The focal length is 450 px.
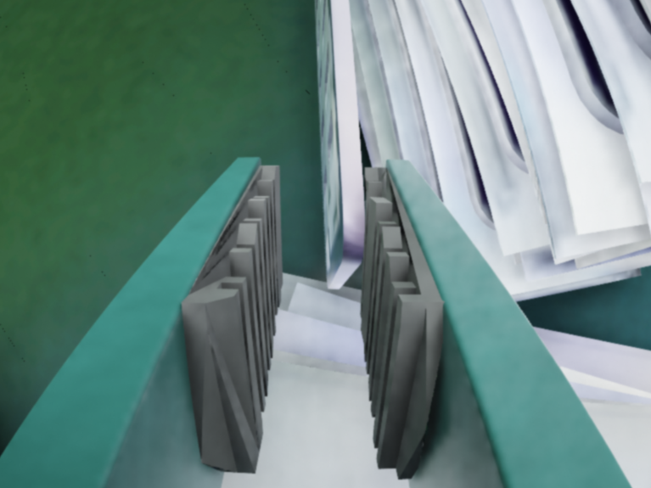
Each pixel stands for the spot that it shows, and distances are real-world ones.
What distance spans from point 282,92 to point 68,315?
0.111m

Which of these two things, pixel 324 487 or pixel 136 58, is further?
pixel 136 58

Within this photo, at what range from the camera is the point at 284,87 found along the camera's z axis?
0.514 feet

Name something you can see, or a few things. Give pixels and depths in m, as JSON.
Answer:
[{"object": "flat rectangular panel", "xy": [344, 134], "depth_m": 0.071}]

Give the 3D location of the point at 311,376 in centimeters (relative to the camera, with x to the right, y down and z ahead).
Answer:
(-0.4, 3.4, 11.3)

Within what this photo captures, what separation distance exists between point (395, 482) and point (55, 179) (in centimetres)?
15.6

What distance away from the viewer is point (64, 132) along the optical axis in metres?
0.151

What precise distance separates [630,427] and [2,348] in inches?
8.84

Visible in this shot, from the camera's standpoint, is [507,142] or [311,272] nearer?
[507,142]

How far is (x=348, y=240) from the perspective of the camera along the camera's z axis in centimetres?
7.0

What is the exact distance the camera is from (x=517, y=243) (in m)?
0.082

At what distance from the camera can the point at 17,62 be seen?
0.509 ft

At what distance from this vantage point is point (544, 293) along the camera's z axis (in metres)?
0.139

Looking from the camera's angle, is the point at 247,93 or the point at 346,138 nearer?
the point at 346,138

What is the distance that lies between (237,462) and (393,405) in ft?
0.060

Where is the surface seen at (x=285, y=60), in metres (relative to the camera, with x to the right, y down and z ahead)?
(-0.015, -0.069, 0.159)

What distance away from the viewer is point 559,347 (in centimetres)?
14.1

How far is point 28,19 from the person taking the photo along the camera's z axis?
0.520 ft
